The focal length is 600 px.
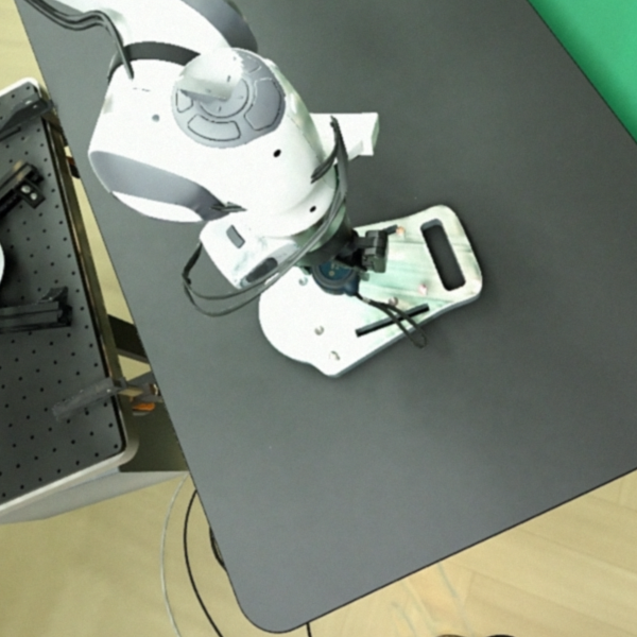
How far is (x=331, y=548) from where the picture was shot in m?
0.705

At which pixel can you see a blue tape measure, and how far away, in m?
(345,278), 0.677 m

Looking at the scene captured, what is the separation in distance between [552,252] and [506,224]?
6.5 centimetres

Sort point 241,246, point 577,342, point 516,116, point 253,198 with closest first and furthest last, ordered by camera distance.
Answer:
point 253,198, point 241,246, point 577,342, point 516,116

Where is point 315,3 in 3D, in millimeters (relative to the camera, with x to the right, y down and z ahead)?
(-4, -472, 899)

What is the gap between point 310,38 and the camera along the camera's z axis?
0.886 meters

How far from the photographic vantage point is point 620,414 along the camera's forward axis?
661 mm

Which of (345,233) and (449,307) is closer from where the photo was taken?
(345,233)

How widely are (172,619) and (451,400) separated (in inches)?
43.40

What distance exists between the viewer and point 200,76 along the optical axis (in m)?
0.405

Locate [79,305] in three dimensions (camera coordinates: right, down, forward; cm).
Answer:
(-34.8, -1.9, 87.1)

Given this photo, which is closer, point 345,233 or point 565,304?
point 345,233

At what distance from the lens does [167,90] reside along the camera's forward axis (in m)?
0.389

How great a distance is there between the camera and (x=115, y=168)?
0.428 metres

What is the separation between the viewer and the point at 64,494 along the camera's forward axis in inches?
50.09

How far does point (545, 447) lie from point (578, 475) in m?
0.044

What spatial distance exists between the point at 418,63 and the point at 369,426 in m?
0.503

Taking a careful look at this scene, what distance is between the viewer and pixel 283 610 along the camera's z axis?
2.302ft
